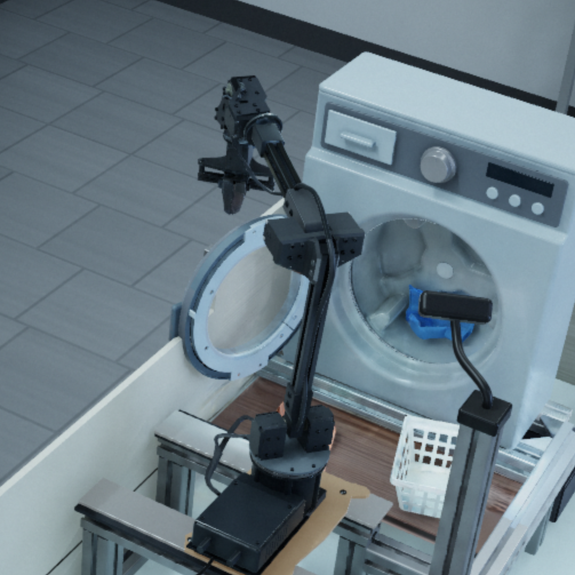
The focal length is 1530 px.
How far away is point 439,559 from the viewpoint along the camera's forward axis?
1.717 meters

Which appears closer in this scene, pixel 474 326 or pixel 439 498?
pixel 439 498

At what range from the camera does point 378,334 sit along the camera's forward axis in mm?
2199

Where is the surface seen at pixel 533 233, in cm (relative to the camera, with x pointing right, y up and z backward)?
(31.6, 6.9, -196.0)

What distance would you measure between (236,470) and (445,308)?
44.8 centimetres

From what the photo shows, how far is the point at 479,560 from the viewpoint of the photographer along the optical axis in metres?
1.935

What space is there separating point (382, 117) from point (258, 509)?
1.810 feet

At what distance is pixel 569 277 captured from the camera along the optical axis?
2.058 m

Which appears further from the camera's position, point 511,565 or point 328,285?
point 511,565

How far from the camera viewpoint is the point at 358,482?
2.097m

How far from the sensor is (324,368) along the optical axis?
2.227 meters

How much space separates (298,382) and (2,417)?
6.112ft

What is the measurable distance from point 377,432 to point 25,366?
1.677m

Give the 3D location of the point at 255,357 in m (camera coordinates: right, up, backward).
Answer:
(-0.044, -0.097, -2.120)

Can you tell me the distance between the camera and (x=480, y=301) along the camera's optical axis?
1.659 metres

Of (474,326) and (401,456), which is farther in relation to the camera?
(474,326)

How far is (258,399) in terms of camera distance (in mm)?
2234
